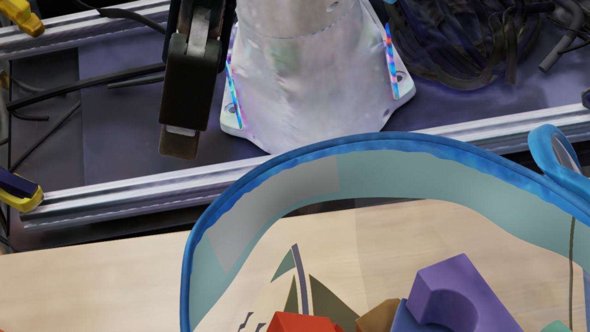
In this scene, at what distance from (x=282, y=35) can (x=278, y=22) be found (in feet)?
0.051

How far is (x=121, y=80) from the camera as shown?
5.539 ft

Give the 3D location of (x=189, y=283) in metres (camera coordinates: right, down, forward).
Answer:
(-0.058, 0.065, 0.945)

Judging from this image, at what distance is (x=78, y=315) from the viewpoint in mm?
1341

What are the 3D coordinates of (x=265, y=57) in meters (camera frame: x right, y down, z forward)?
(-0.026, -0.096, 1.504)

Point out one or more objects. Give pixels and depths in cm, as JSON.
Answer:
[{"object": "purple arch", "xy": [434, 289], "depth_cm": 104.3}]

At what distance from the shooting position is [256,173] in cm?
101.9

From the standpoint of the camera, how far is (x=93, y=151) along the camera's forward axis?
162.4 cm

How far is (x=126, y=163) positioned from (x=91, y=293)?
0.892ft

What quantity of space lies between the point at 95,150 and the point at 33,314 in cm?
30.7

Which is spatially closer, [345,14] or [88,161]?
[345,14]

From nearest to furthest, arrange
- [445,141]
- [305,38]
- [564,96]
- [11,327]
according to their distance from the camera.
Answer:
[445,141] → [11,327] → [305,38] → [564,96]

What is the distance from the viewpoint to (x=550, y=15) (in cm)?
162.3

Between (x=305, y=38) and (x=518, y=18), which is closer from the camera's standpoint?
(x=305, y=38)

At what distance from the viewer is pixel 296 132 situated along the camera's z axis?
1549 millimetres

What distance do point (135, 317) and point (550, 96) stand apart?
1.572 feet

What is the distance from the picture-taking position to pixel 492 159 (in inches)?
39.83

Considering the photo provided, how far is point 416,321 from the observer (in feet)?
3.539
